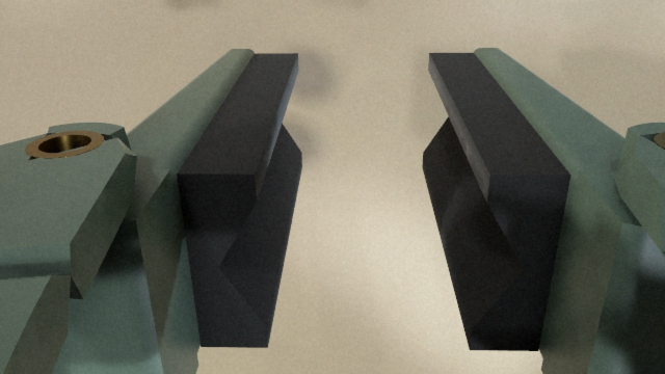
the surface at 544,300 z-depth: 2.4 in
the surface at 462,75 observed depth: 3.4 in
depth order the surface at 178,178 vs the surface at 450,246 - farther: The surface at 450,246
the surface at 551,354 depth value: 2.4 in
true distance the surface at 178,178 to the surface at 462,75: 1.9 in
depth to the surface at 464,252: 2.9 in
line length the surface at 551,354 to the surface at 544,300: 0.2 in
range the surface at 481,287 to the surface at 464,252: 0.3 in
